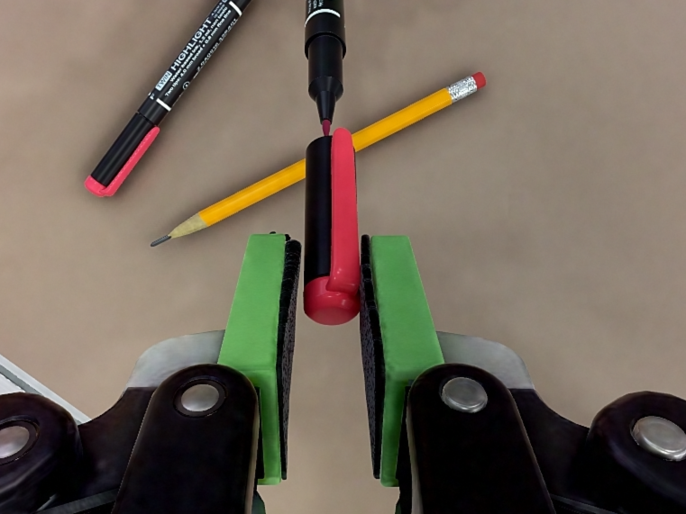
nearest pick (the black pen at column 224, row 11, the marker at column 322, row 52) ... the marker
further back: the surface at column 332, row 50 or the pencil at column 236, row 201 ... the pencil at column 236, row 201
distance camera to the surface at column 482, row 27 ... 0.242 meters
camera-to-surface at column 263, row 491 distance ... 0.245 meters
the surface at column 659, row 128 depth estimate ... 0.247 meters
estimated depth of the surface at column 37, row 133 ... 0.235 meters
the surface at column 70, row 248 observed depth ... 0.238 meters
